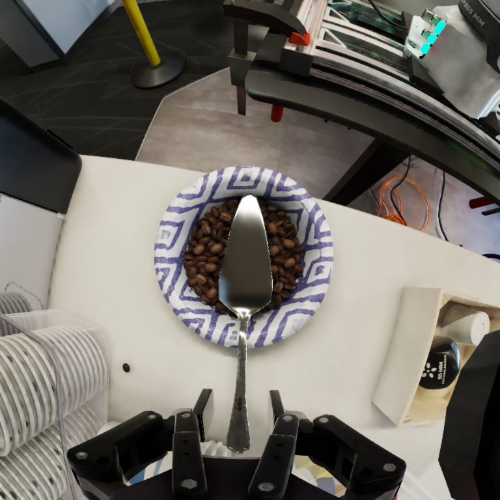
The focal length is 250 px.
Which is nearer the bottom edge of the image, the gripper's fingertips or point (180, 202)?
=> The gripper's fingertips.
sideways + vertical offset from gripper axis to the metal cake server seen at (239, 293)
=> 0.1 inches to the left and 2.9 inches up.
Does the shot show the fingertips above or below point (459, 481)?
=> Above.
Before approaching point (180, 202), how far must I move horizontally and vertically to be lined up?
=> 2.0 inches to the left and 5.9 inches up.
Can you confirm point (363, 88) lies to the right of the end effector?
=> Yes.
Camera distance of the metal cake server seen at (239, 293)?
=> 8.2 inches.
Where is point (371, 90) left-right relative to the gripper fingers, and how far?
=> 6.4 inches to the right.
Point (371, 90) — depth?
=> 9.9 inches.
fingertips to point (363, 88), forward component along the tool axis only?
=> 2.6 inches.
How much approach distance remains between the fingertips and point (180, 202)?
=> 1.4 inches.
